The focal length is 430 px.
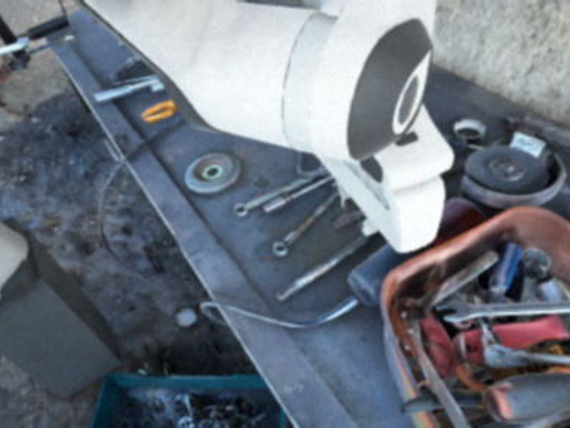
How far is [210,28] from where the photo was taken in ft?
0.930

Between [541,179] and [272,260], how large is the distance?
1.260ft

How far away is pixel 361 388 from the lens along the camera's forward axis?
20.81 inches

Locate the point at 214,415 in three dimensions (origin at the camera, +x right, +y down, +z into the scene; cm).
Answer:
(-13.6, 38.7, 82.5)

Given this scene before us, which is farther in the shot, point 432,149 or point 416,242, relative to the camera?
point 416,242

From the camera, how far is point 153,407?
83.2cm

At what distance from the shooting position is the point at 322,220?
2.329ft

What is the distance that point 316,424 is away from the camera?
50.0 cm

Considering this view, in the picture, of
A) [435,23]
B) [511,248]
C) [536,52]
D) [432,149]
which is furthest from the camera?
[435,23]

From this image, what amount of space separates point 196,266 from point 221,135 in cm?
33.2

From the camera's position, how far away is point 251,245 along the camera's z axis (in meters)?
0.694

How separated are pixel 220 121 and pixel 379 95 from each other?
0.117 meters

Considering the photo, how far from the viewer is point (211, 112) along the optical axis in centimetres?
31.1

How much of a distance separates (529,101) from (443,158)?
2.082ft

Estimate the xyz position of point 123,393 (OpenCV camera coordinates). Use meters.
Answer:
(-0.335, 0.372, 0.879)

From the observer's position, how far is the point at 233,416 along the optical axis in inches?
32.35

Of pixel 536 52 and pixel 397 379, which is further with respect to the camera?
pixel 536 52

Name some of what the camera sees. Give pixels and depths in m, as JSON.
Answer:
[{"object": "grey wrench", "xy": [315, 213], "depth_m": 0.713}]
